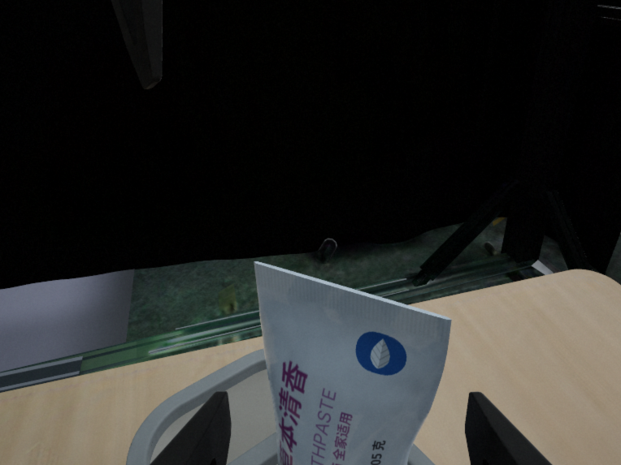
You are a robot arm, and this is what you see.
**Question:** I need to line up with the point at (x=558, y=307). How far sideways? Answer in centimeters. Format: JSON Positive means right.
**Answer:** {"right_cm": 17.7}

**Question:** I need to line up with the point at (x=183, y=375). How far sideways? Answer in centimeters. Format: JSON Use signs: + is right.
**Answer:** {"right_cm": -10.8}

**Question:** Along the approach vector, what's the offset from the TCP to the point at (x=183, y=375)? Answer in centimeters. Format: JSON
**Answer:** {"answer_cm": 15.2}

